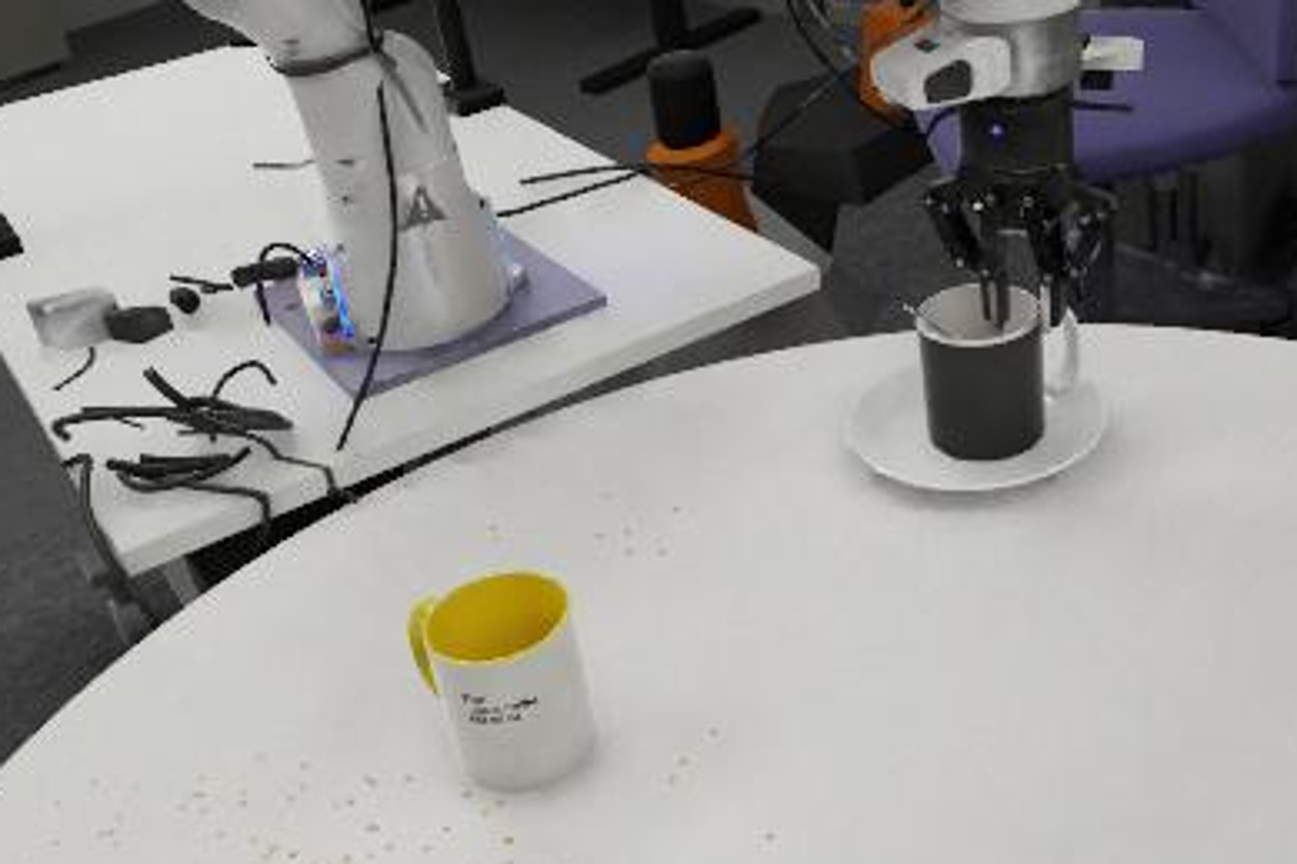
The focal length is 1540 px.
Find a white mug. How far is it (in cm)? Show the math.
Location: (535, 725)
Edge pixels: (479, 577), (532, 790)
Apparent size = √((532 - 479)² + (790 - 577)²) = 219 px
True size ≈ 12.3 cm
Distance from the camera = focal length · true size / apparent size = 1540 · 12.3 / 219 = 86.5 cm
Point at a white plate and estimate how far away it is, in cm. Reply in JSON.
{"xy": [885, 428], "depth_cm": 115.1}
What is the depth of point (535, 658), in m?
0.826
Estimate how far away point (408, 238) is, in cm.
122.9
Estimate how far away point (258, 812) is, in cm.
87.7
